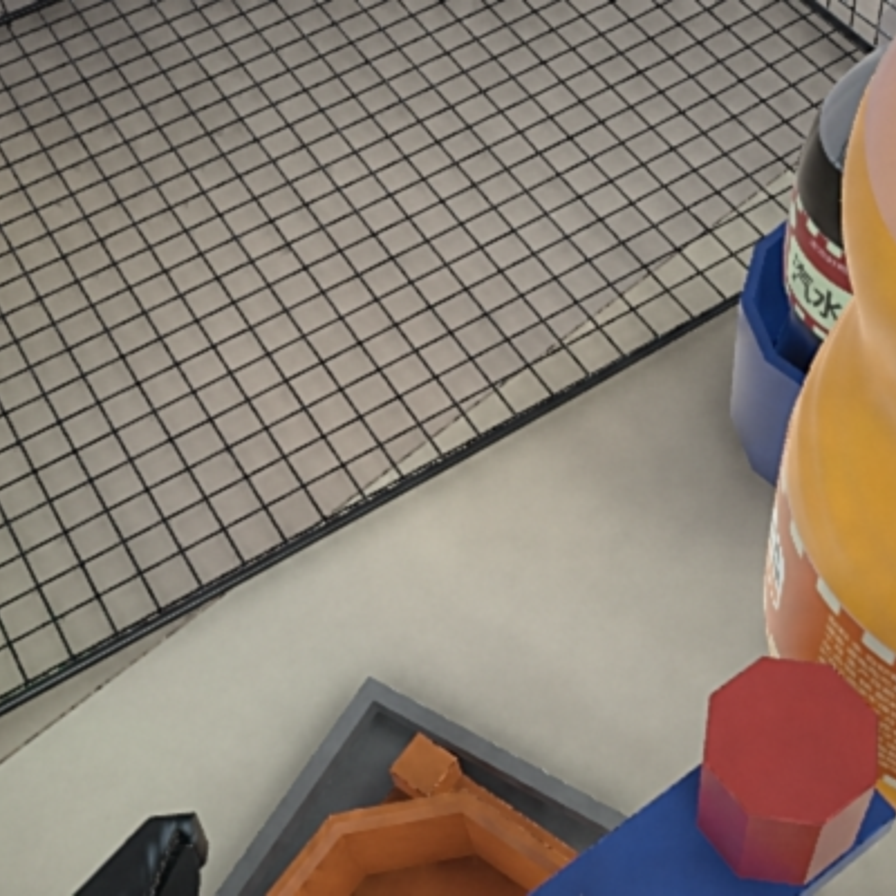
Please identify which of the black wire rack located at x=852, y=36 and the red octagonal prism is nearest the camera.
The red octagonal prism
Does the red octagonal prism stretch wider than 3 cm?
No
